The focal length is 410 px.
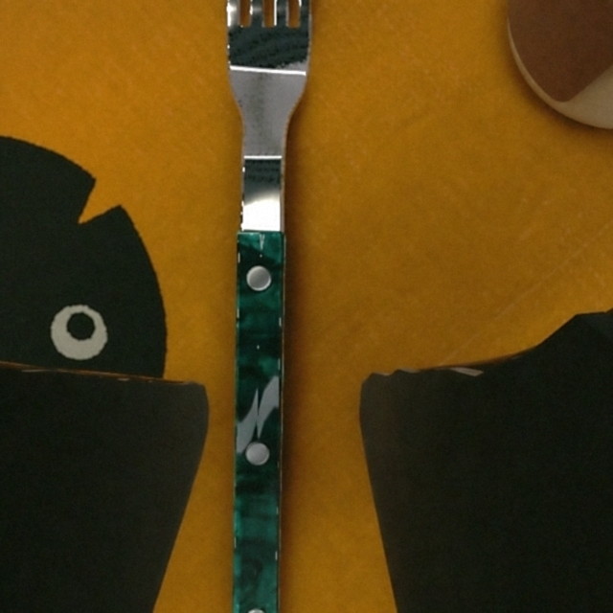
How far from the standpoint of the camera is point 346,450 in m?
0.12

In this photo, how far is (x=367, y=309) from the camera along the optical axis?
0.395 feet

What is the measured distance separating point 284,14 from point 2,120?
8.8 cm

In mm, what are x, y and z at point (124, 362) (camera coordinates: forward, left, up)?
(120, 54, -16)

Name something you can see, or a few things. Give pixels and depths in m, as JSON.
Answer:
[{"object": "fork", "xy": [269, 69], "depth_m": 0.118}]

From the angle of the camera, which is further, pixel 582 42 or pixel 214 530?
pixel 214 530

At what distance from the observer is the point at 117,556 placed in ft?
0.17

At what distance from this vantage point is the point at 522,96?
12.2 centimetres

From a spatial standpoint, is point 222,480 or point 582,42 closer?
point 582,42

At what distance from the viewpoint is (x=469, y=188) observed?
0.12 metres

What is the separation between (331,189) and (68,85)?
0.08 meters

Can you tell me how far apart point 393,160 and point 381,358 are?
0.06 metres

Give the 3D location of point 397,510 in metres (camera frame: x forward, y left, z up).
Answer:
(0.062, -0.014, -0.031)

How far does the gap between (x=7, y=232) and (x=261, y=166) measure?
78 millimetres

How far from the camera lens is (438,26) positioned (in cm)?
12.1

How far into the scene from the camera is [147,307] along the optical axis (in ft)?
0.39

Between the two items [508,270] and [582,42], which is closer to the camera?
[582,42]

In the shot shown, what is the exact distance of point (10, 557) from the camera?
34mm
